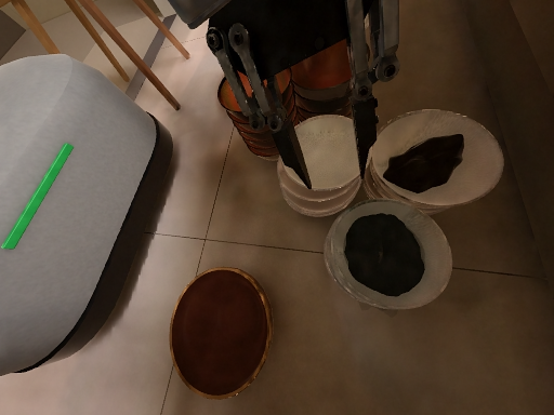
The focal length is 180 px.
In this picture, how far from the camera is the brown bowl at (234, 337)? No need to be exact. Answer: 31 centimetres
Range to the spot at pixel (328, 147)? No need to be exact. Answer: 28 centimetres
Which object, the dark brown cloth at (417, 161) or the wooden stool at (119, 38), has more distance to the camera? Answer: the wooden stool
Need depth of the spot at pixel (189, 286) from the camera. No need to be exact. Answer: 29 centimetres
